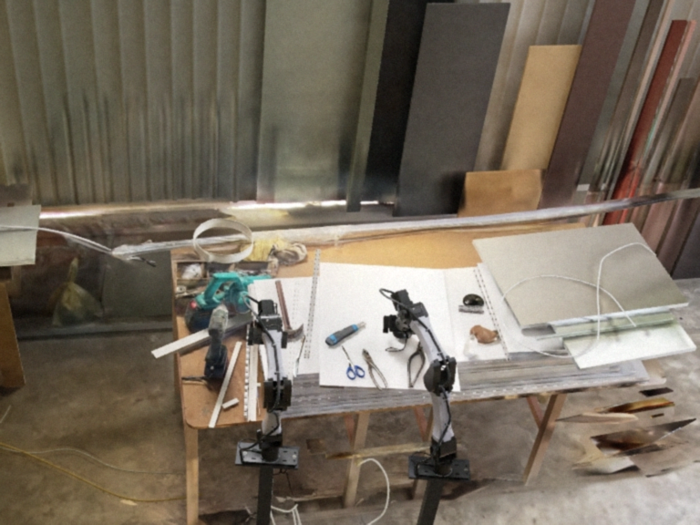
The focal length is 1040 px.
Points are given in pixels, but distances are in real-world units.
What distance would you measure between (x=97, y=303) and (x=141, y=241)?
0.401 m

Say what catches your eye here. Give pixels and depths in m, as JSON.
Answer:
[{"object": "board", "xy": [552, 271], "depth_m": 4.167}, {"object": "white strip", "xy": [179, 347], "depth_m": 4.026}]

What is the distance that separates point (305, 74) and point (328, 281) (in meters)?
1.098

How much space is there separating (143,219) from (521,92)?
190.3cm

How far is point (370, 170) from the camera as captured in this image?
200.88 inches

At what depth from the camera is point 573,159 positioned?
16.898 feet

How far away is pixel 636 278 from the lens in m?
4.183

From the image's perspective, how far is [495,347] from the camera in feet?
12.900

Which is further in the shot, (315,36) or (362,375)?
(315,36)

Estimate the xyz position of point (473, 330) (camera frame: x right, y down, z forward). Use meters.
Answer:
(0.472, 0.259, 3.965)

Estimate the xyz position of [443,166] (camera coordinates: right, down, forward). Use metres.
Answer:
(0.456, -0.469, 5.069)

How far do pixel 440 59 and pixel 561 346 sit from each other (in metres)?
1.473

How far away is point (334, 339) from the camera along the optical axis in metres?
3.828

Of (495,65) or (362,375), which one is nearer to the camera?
(362,375)

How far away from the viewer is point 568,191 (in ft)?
17.367

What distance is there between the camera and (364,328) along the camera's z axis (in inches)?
154.02

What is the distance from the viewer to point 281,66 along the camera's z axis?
4615mm

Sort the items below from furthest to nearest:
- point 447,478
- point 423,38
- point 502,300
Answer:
point 423,38, point 502,300, point 447,478
